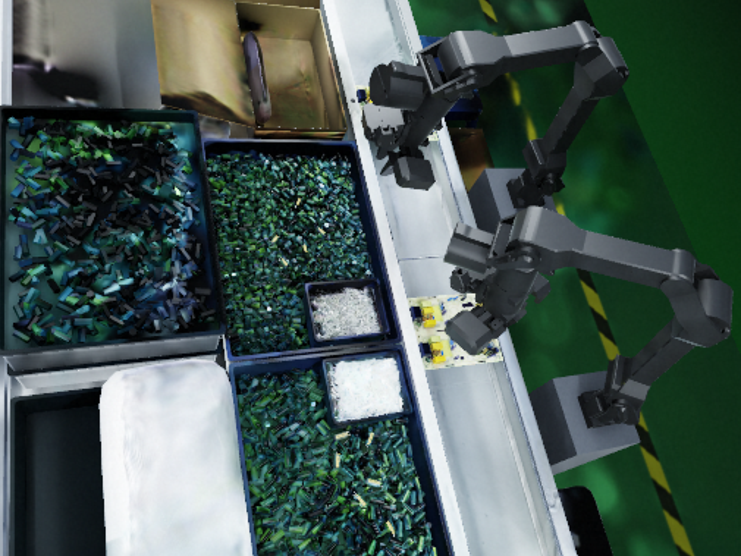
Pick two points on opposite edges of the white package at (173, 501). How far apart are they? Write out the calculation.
Actual size ≈ 16.8 cm
Opposite edges: (104, 505), (244, 498)
Apparent size = √((244 - 104)² + (505 - 498)²) = 140 px
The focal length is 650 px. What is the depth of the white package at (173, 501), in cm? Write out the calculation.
Distance from the camera = focal length · actual size / apparent size = 650 · 16.8 / 140 = 78.0 cm
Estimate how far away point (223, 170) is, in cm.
112.1
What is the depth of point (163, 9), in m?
1.150
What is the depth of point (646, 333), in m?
2.211
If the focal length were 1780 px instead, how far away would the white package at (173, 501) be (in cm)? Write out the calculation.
Distance from the camera = focal length · actual size / apparent size = 1780 · 16.8 / 140 = 213.6 cm
